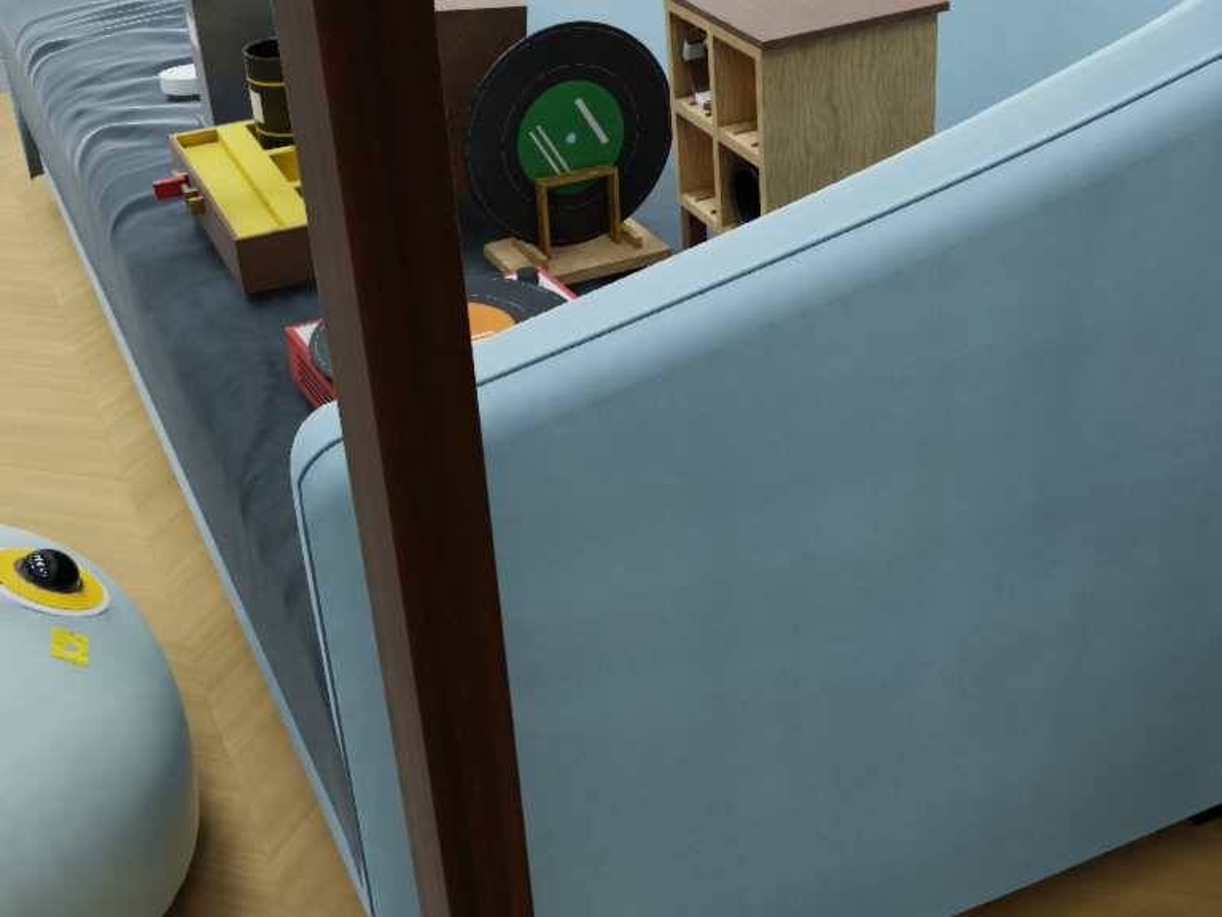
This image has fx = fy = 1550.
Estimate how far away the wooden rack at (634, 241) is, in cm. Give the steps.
Real size ≈ 8.2 cm
Opposite edges: (559, 173), (584, 280)
Size in pixels = sqrt((584 - 559)^2 + (280 - 173)^2) = 110 px
Depth = focal length * real size / size in pixels = 1550 * 8.2 / 110 = 115.5 cm
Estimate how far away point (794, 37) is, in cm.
93.5
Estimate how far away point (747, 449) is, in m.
0.800
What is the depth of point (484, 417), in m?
0.732
